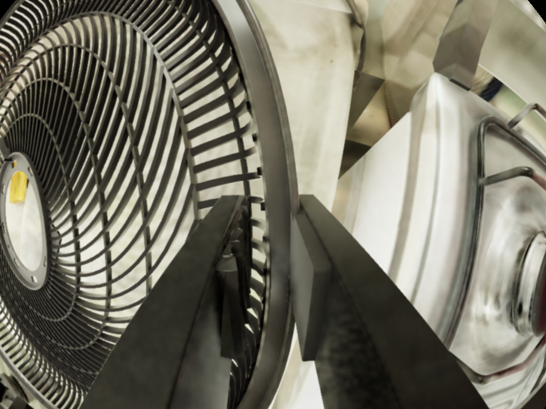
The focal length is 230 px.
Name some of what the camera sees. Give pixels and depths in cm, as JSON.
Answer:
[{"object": "stove", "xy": [447, 342], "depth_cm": 8.4}, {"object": "black round fan guard", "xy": [55, 326], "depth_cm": 13.2}]

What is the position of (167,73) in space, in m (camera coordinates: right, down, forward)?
(-0.060, -0.076, 0.108)

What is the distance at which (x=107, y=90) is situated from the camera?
11.3 cm

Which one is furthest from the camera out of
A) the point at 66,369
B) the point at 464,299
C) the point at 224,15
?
the point at 66,369

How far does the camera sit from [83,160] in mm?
116

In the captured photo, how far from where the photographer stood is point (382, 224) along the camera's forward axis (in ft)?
0.502

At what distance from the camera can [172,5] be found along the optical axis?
0.100 metres

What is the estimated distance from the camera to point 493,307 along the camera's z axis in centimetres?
9.3

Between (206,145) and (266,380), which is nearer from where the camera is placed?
(266,380)

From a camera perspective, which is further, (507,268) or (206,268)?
(507,268)

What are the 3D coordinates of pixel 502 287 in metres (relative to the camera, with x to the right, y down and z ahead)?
(0.154, 0.053, 0.092)

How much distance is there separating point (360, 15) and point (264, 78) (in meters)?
0.178

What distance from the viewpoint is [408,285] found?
9.7 cm

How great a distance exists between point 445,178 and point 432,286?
5.6 centimetres

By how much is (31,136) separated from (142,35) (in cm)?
13.1

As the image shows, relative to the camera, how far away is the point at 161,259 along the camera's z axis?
0.118 metres

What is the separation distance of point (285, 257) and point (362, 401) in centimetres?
5.4

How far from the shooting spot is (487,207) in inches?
3.82
